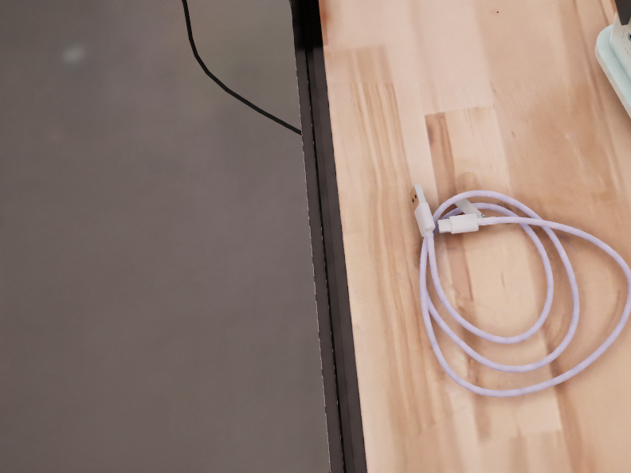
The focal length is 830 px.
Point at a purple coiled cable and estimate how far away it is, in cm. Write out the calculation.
Pixel: (452, 224)
Edges: (518, 201), (537, 391)
Size in pixels = sqrt((537 - 518)^2 + (391 - 201)^2) = 191 px
Real size ≈ 11.3 cm
Distance from the camera = focal length * real size / size in pixels = 830 * 11.3 / 191 = 49.1 cm
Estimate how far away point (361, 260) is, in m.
0.506
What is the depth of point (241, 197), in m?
1.483
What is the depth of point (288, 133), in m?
1.533
